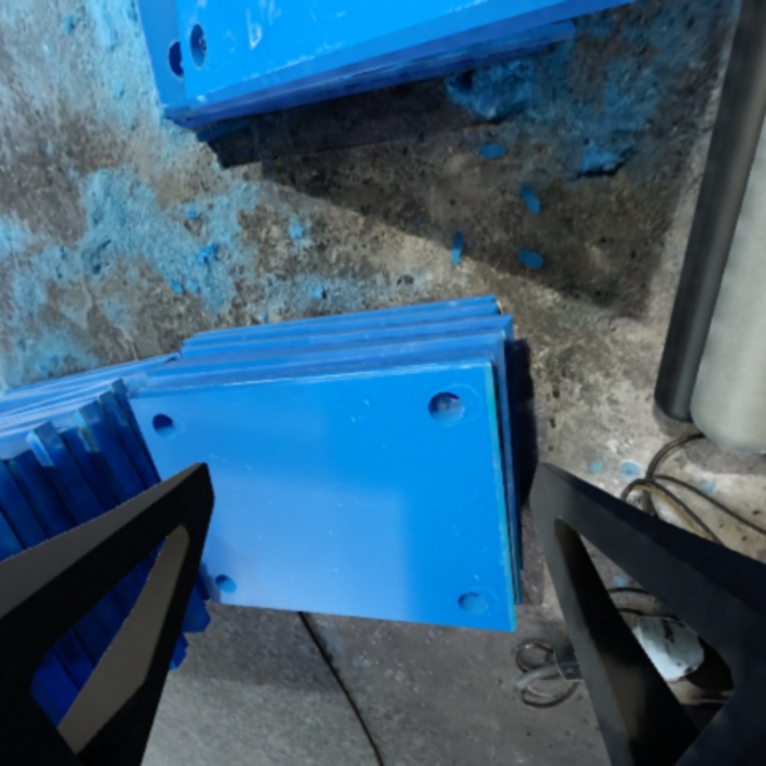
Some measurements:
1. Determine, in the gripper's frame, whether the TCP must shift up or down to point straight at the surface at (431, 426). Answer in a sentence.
To aim directly at the surface at (431, 426), the end effector must shift, in its own frame, down.
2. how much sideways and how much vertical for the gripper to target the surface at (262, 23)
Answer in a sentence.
I'd say 9.1 centimetres to the left and 18.1 centimetres up.
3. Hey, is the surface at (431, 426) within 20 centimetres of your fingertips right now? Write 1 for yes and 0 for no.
0
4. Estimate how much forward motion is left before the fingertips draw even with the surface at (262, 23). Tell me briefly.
Estimated 38.6 centimetres.
